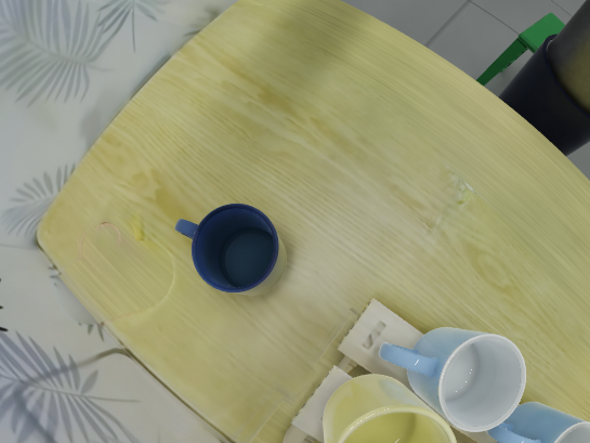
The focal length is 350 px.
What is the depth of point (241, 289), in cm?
29.4
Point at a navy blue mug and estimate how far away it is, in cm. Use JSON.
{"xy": [244, 235], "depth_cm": 39.0}
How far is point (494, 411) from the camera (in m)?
0.25
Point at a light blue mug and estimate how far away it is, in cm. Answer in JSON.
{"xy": [446, 361], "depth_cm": 23.9}
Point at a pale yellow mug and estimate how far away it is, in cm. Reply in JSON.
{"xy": [363, 417], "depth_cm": 17.8}
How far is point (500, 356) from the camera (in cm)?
26.9
